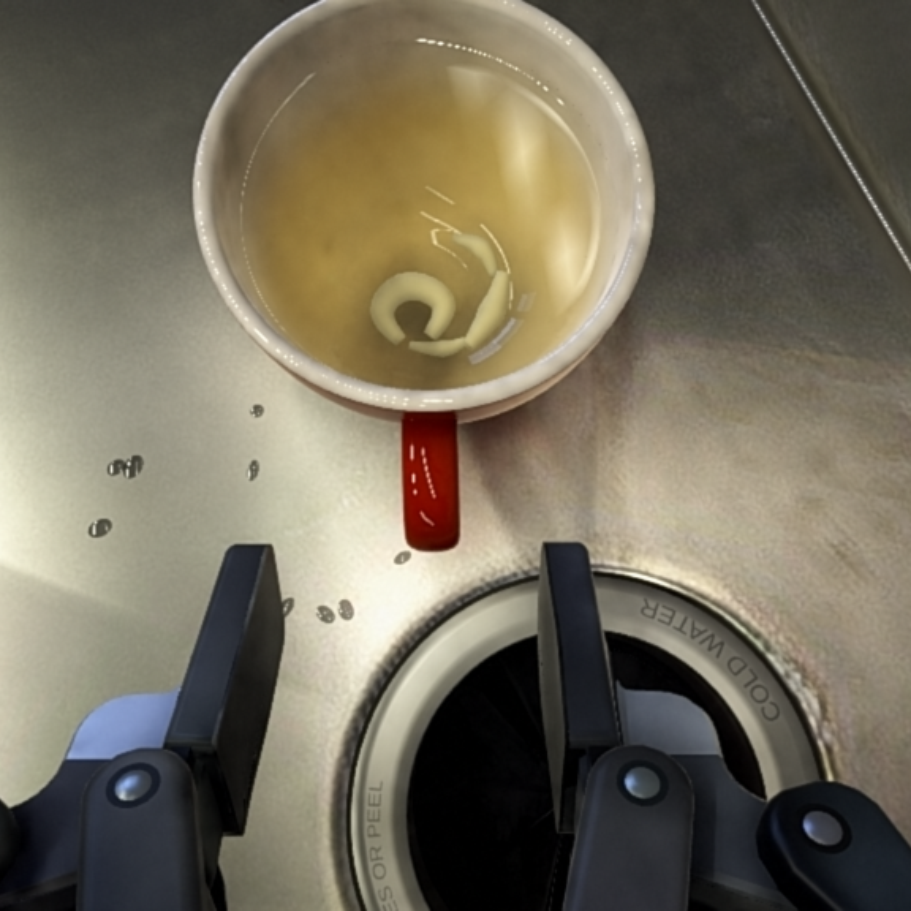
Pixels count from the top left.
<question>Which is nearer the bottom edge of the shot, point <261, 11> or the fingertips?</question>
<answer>The fingertips are nearer the bottom of the shot than point <261, 11>.</answer>
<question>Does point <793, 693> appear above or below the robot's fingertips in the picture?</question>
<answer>Point <793, 693> appears below the robot's fingertips in the picture.</answer>
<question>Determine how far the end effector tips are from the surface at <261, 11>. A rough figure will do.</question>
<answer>The fingertips are 19 cm from the surface at <261, 11>.</answer>
